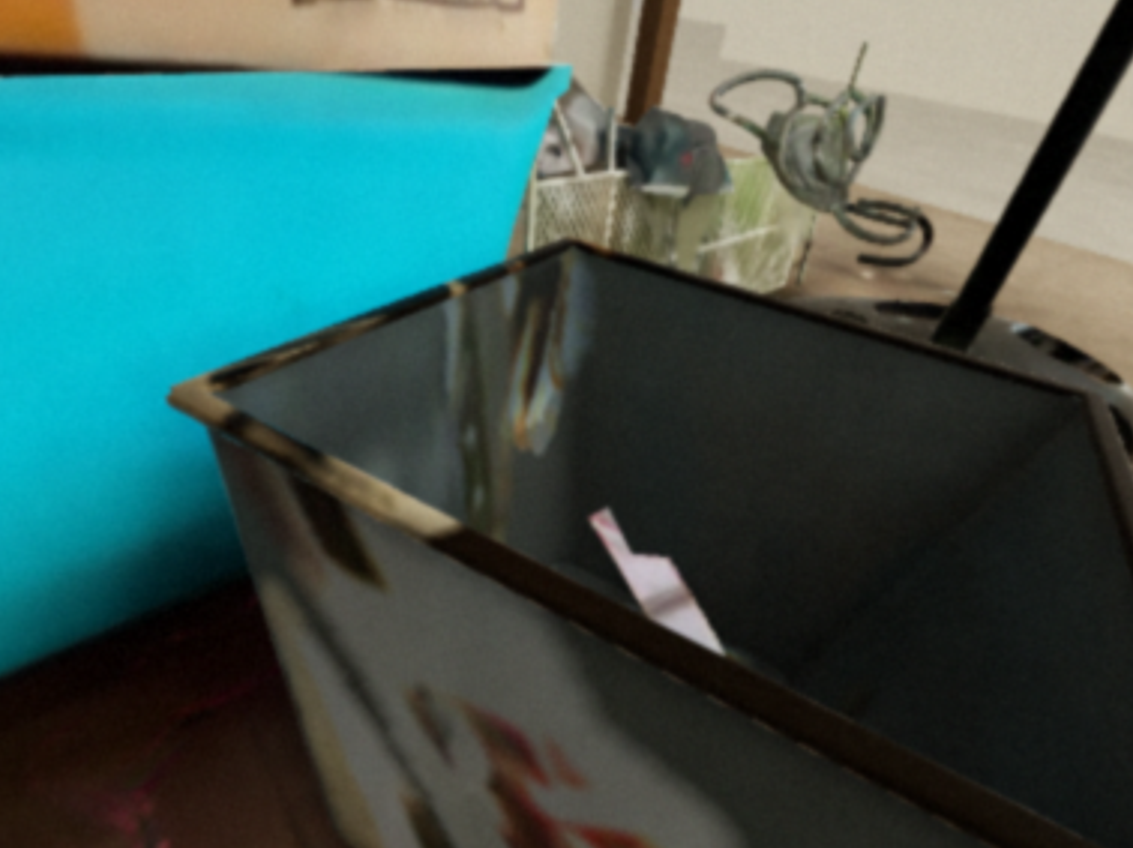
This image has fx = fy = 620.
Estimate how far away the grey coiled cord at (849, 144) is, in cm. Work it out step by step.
Actual span ≈ 10.0 cm
Edge pixels: (792, 197), (883, 113)
Apparent span = √((883 − 792)² + (197 − 113)²) = 124 px
Depth = focal length × actual span ÷ apparent span = 620 × 10.0 ÷ 124 = 50.0 cm
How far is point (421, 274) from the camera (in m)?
0.368
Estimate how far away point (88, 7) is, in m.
0.207
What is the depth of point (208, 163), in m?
0.251
